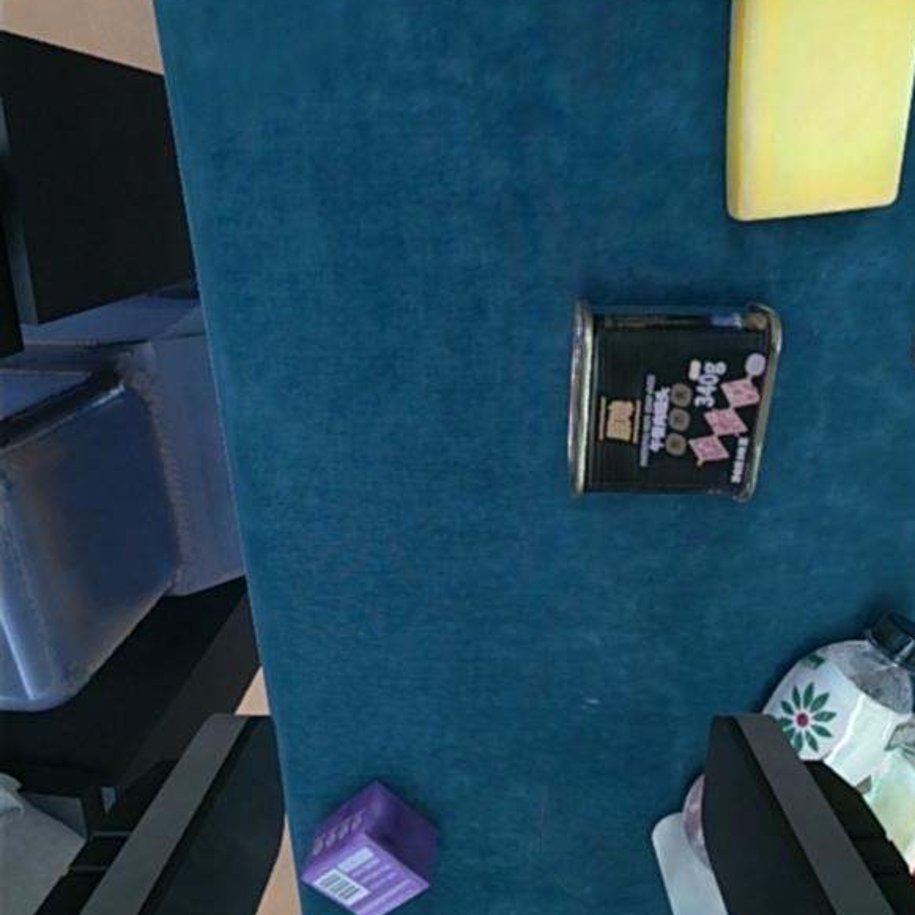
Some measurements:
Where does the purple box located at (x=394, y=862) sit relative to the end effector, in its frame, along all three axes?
Left by 7.5 centimetres; down by 34.2 centimetres; forward by 27.8 centimetres
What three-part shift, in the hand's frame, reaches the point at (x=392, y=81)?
Left by 5.0 centimetres; up by 14.1 centimetres; forward by 27.3 centimetres
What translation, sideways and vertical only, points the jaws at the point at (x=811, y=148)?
Right by 13.3 centimetres; up by 10.7 centimetres
